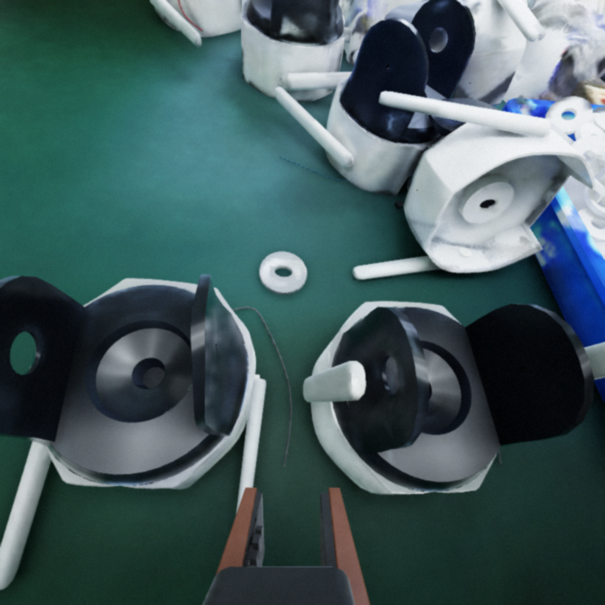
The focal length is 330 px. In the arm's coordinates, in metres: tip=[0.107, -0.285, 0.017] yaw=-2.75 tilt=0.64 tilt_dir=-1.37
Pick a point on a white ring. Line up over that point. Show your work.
White ring: pixel (280, 284)
Spot straight below the gripper: (274, 492)
Error right in the picture ≈ -0.001 m
Error up in the picture ≈ 0.158 m
Picture right, in the arm's axes = (cos(yaw), sin(yaw)) = (cos(-2.75), sin(-2.75)) = (-0.924, -0.382)
Picture up, in the arm's axes = (-sin(yaw), cos(yaw)) = (0.382, -0.924)
Move = error right × picture right + error up × picture up = -0.001 × (-0.924, -0.382) + 0.158 × (0.382, -0.924) = (0.061, -0.146) m
Goal = tip + move = (0.107, -0.285) + (0.061, -0.146) = (0.168, -0.431) m
Length of the move = √(0.061² + (-0.146)²) = 0.158 m
Already lined up (within 0.02 m)? 0.158 ≥ 0.02, so no
